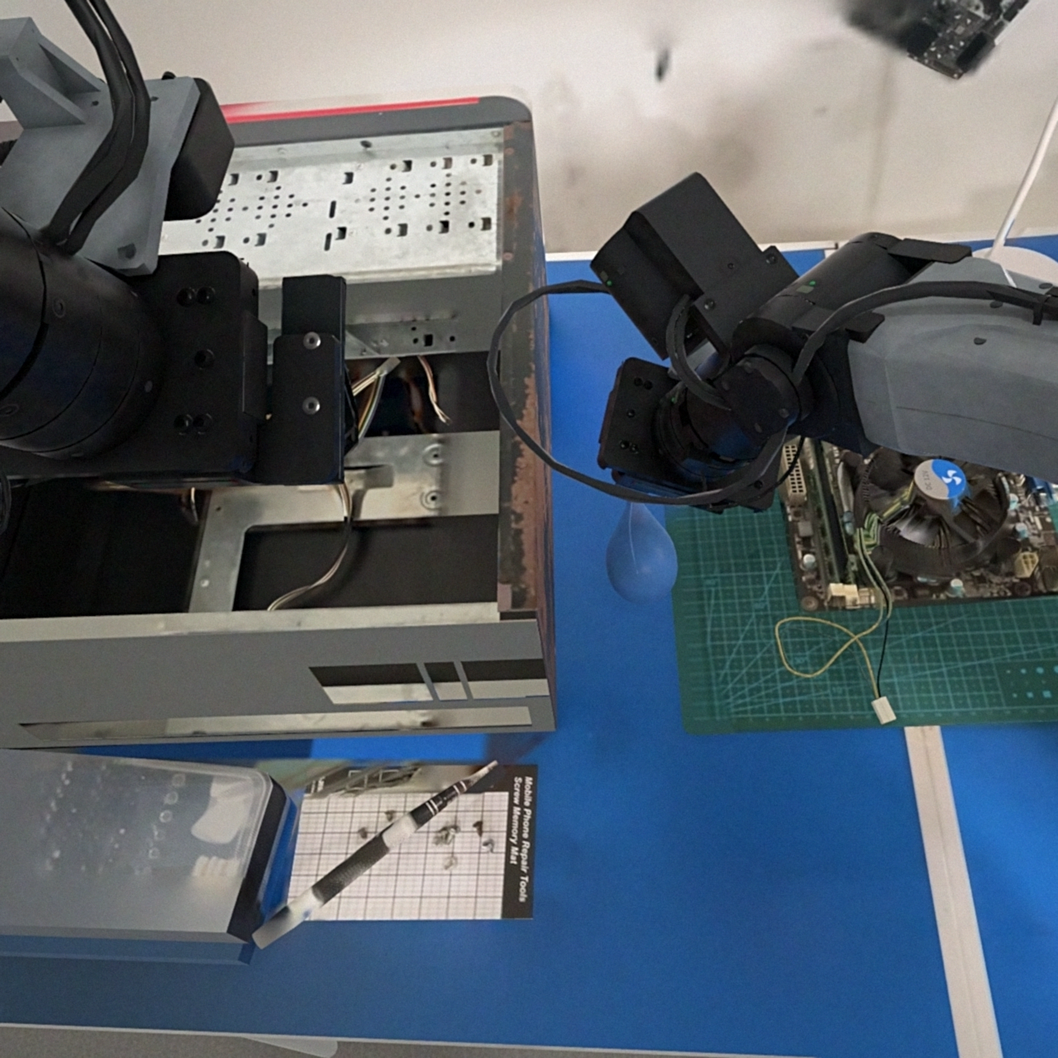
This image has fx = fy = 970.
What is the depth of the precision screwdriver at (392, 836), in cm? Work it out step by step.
Real size ≈ 15.3 cm
Opposite edges: (256, 943), (471, 775)
Size in pixels = √((471 − 256)² + (943 − 775)²) = 273 px
Depth = focal length × real size ÷ size in pixels = 970 × 15.3 ÷ 273 = 54.4 cm
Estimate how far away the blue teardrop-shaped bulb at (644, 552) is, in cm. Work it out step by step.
Real size ≈ 4.4 cm
Opposite edges: (606, 552), (675, 552)
Size in pixels = 675 − 606 = 69 px
Depth = focal length × real size ÷ size in pixels = 970 × 4.4 ÷ 69 = 61.9 cm
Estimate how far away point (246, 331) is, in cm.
28.7
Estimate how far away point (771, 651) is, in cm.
62.0
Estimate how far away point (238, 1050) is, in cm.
120.0
